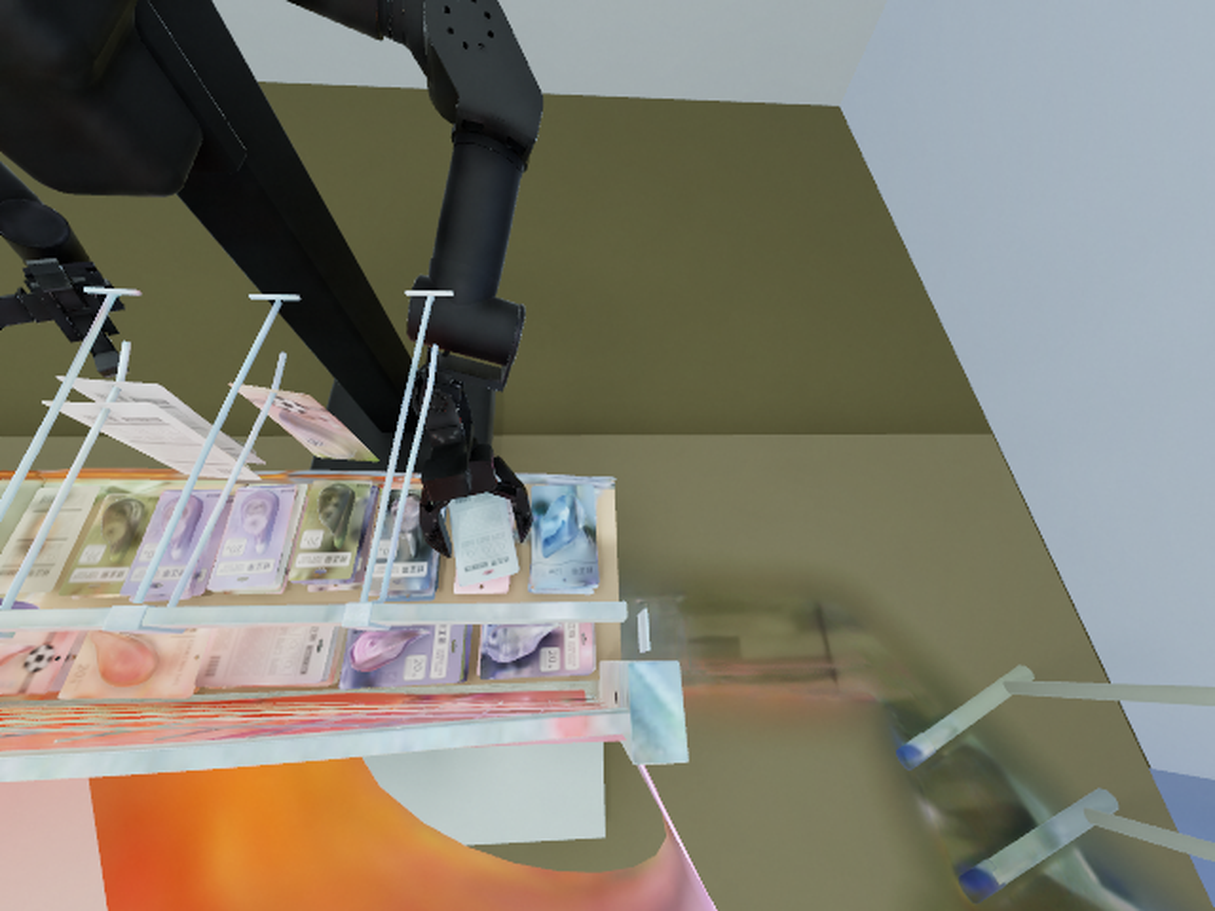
**Question:** Estimate the actual length of the purple correction tape pack at 259,560. Report lengths in inches.
**Answer:** 5.7

**Question:** In this image, is the purple correction tape pack at 259,560 narrower than 2 in? Write 1 for yes and 0 for no.
**Answer:** 0

**Question:** distance the blue pack at 572,526 and the peg hook at 192,483
Report lengths in inches.
**Answer:** 17.0

**Question:** Quick one: depth of the blue pack at 572,526 (inches)?
**Answer:** 26.2

